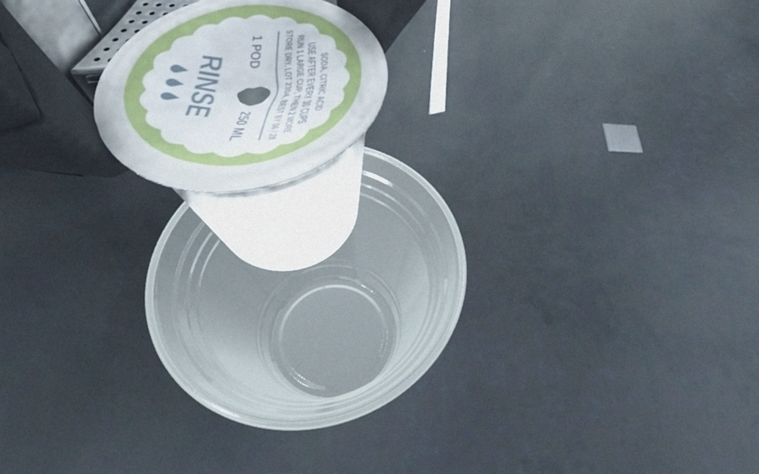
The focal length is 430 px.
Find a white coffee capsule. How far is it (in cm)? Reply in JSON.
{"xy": [268, 149], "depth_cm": 6.8}
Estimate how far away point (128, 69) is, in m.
0.08
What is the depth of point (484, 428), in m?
0.17
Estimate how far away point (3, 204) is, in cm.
23.3
